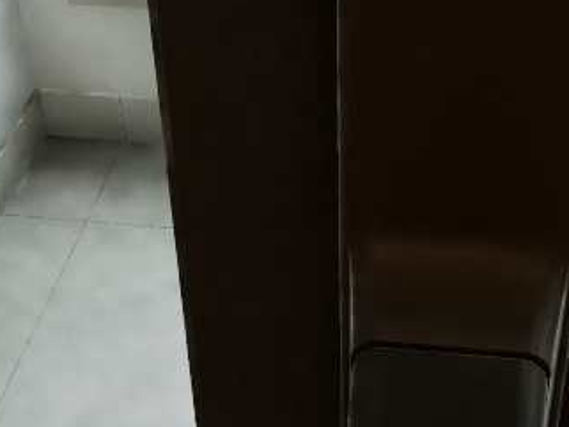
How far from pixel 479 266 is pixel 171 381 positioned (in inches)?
60.79

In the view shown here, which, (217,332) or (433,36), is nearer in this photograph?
(433,36)

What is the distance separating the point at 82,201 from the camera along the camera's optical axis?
199.8 cm

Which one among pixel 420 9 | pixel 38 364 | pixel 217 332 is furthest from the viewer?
pixel 38 364

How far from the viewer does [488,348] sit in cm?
13.9

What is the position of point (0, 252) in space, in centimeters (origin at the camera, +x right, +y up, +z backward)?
(-42.7, -6.0, -189.9)

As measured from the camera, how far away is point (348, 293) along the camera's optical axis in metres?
0.152

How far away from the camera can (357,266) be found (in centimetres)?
14.7

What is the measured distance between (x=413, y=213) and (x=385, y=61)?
0.020m

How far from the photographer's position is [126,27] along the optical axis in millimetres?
2011

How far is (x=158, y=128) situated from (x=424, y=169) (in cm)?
198.4

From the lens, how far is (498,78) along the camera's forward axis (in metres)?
0.132

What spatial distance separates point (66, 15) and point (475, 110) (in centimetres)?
194.1

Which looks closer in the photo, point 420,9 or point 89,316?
point 420,9

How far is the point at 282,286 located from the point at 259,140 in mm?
25

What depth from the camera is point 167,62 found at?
0.162 m

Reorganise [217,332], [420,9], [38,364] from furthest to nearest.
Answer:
[38,364], [217,332], [420,9]

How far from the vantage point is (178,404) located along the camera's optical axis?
1.627m

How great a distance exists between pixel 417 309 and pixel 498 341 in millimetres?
10

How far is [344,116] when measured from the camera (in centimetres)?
14.0

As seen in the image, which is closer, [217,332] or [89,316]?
[217,332]

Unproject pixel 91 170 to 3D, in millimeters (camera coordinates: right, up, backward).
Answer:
(-316, 69, -2065)

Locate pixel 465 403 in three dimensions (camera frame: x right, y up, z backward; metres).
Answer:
(0.020, -0.021, -0.136)
